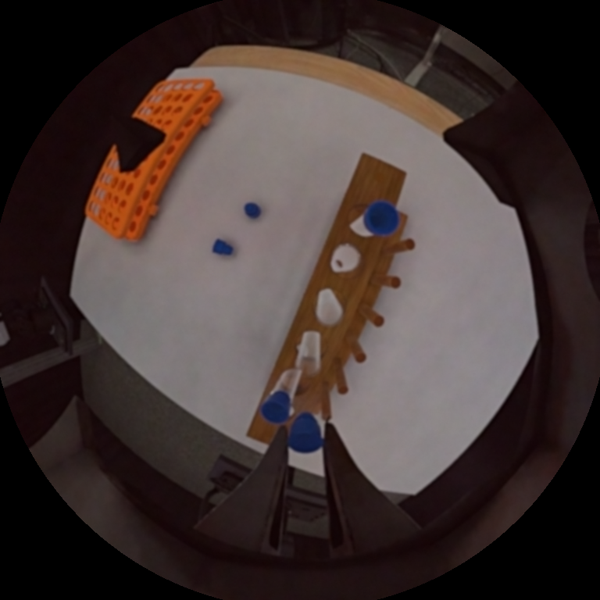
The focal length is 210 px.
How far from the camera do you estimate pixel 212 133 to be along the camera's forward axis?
0.199 metres

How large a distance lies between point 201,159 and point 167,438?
5.083 ft

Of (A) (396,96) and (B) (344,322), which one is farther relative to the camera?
(A) (396,96)

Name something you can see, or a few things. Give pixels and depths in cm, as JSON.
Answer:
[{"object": "orange plastic test tube rack", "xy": [187, 110], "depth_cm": 15.5}, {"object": "clear test tube", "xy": [312, 345], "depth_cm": 12.7}]

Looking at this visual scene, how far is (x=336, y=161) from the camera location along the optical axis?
0.194 metres

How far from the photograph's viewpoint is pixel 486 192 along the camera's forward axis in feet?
0.584

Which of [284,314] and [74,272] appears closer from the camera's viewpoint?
[284,314]

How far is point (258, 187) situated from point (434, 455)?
0.457 m

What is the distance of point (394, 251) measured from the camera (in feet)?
0.528

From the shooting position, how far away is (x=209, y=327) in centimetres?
23.0

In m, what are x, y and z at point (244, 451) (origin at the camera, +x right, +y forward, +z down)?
(-0.305, 0.950, 0.838)

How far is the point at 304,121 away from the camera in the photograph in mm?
189

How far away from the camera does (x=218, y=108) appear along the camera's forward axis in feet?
0.631

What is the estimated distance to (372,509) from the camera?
3.4 cm

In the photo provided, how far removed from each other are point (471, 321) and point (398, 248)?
0.160 meters

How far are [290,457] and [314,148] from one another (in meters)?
0.397

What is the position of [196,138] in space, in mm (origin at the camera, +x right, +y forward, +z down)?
(-136, 201, -212)

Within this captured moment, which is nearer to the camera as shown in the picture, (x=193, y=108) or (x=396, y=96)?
(x=193, y=108)
